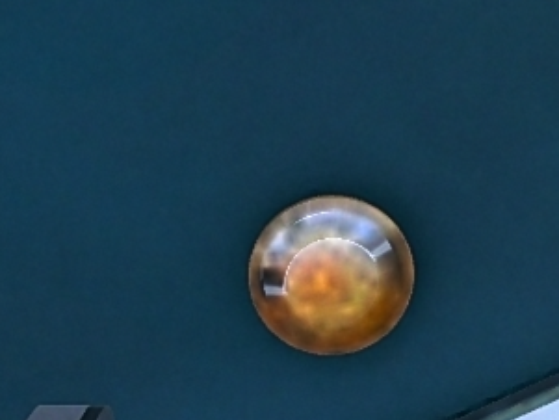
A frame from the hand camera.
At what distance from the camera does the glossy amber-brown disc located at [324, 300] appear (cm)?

~15.1 centimeters

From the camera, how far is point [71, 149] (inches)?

~6.1 inches

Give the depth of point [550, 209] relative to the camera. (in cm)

~15.7 centimeters

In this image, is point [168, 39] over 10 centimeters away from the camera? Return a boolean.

true

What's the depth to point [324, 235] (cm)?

~14.9 centimeters

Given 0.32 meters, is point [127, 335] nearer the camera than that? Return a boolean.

true

